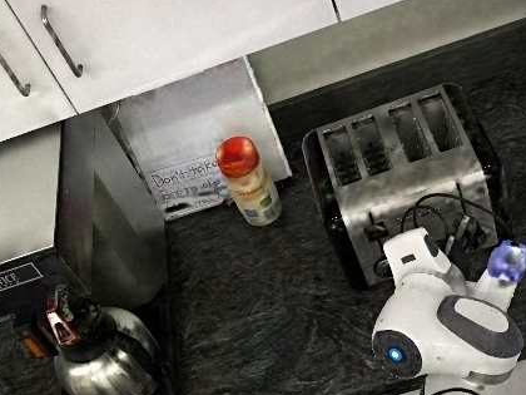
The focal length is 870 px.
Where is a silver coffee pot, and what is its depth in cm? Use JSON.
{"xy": [103, 379], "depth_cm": 138.2}
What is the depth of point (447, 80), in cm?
170.0
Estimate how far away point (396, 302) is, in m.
1.118
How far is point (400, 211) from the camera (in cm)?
134.7
